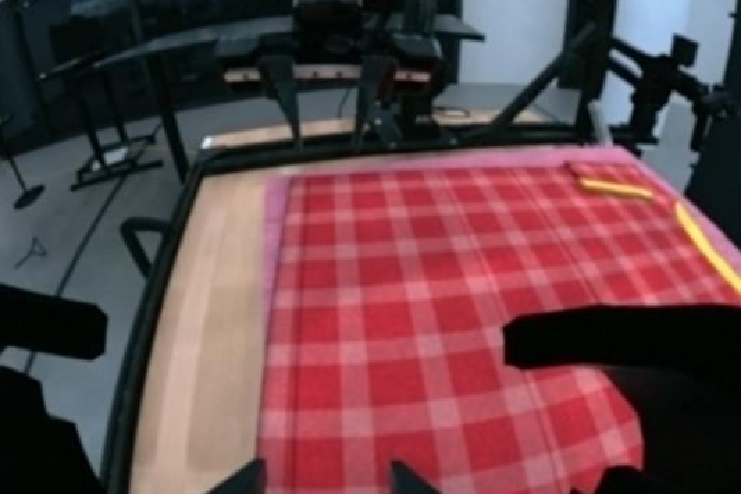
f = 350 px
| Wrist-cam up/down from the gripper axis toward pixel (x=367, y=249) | up |
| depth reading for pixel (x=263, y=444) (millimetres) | 140 |
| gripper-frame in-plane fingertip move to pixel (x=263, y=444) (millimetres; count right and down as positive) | (-31, 19) |
